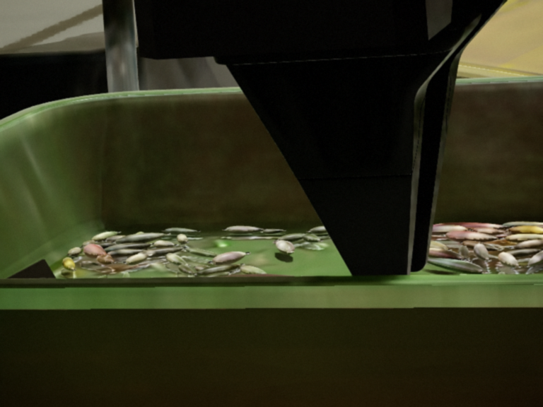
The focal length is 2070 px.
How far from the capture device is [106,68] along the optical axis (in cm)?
109.2

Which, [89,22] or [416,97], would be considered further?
[89,22]

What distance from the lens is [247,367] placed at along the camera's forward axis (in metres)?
0.467

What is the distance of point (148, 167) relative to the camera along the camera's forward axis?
0.737 meters

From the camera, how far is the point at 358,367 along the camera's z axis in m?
0.459

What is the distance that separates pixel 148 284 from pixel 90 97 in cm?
28.3

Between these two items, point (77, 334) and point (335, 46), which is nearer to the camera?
point (335, 46)

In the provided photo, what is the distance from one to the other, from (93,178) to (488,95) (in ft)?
0.475

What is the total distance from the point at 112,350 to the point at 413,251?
94 mm

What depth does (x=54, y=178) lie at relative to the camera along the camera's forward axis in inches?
28.35

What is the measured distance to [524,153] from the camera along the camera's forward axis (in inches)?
27.40

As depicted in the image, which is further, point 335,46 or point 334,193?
point 334,193

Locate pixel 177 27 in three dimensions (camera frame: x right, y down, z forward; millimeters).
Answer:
(-19, -36, 424)

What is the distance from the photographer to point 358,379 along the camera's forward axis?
1.510ft

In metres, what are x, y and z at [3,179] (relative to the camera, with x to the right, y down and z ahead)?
(-0.089, -0.008, 0.683)

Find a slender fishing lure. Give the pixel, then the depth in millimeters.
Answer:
(464, 268), 635 millimeters

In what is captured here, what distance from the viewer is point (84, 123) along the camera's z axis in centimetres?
73.3
